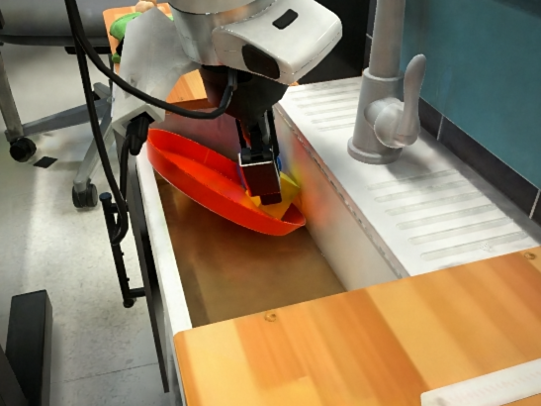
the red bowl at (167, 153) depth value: 22.5 inches
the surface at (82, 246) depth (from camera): 50.7 inches
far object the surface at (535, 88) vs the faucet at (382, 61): the faucet at (382, 61)
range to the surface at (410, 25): 18.2 inches
